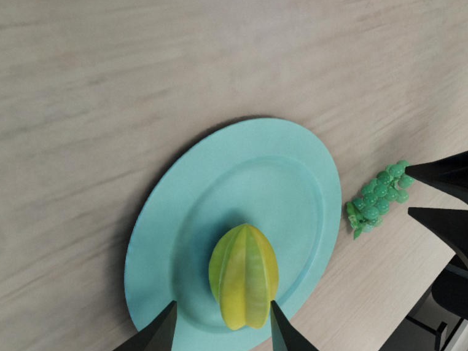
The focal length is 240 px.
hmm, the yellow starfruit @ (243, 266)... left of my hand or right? From what I can see, right.
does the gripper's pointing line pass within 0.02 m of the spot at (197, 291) No
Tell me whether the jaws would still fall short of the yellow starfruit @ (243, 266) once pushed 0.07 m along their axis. No
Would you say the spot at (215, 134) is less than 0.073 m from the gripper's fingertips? No
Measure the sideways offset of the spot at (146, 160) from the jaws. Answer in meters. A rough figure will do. 0.05 m to the left, roughly.
